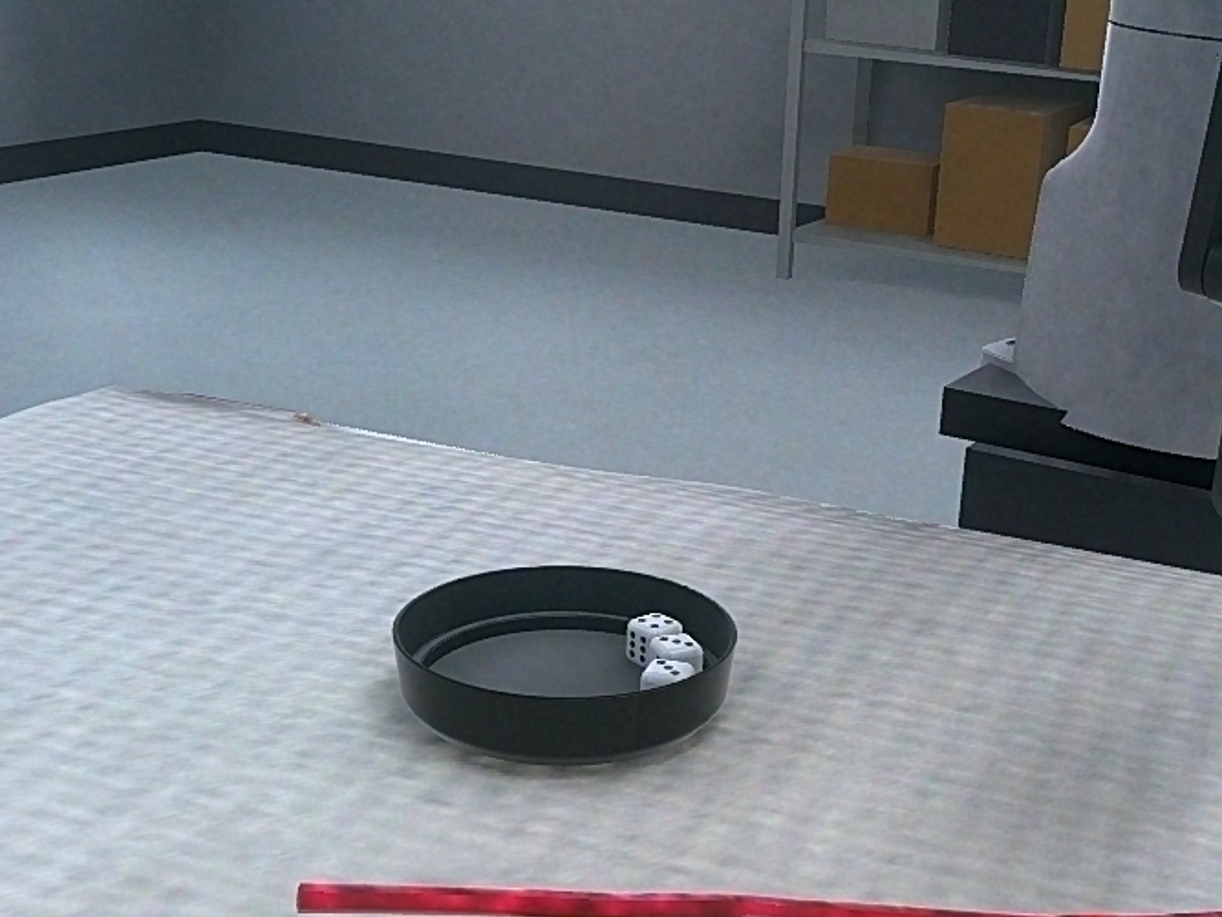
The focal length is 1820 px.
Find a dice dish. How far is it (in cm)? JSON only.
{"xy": [518, 700], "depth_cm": 40.1}
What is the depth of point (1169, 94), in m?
0.622
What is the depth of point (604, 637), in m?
0.474
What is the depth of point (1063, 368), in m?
0.671
